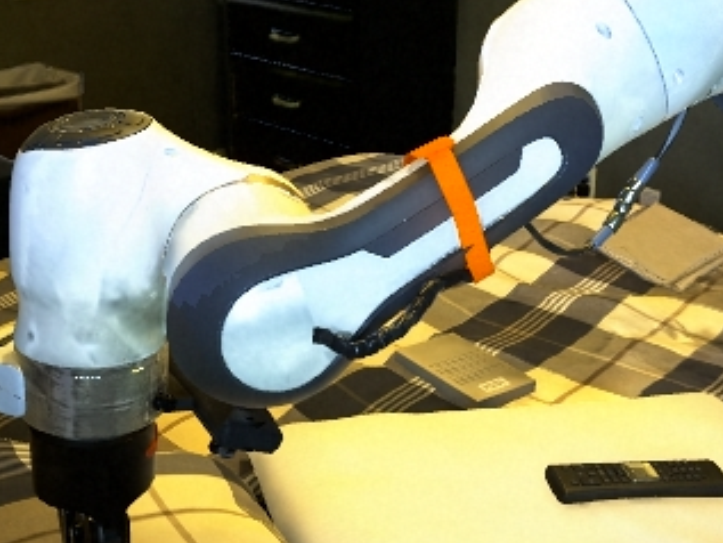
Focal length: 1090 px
Operator: What is the distance between the black remote seen at (x=573, y=484) and the folded grey cloth seen at (x=673, y=240), measured point to point?
Robot: 0.837 meters
Operator: I'd like to know the distance between the small grey box seen at (x=468, y=375) and the spot at pixel (x=500, y=320).
Robot: 0.221 meters
Operator: Compute the depth of the spot at pixel (x=580, y=509) in camera coordinates.
Robot: 1.071 meters
Operator: How far away from the viewer does the black remote seen at (x=573, y=484) sit?
Robot: 1.080 meters
